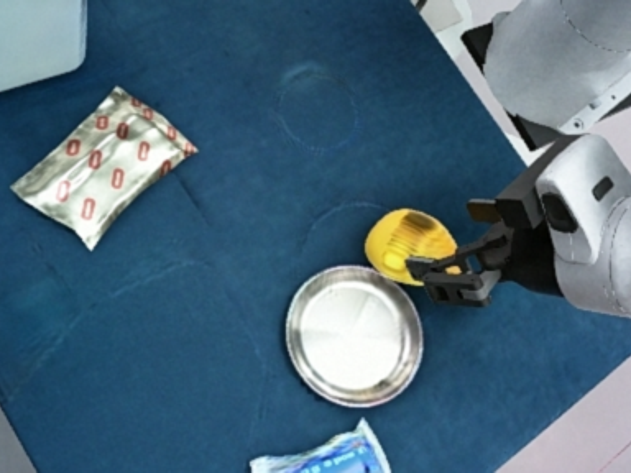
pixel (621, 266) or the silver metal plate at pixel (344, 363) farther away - The silver metal plate at pixel (344, 363).
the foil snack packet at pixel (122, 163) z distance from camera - 69.5 centimetres.
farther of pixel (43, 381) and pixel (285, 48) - Pixel (285, 48).
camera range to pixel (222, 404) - 65.7 centimetres.
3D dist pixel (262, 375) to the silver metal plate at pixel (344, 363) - 8.2 centimetres.
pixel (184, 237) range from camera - 70.2 centimetres.
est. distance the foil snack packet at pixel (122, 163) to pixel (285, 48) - 23.6 centimetres.
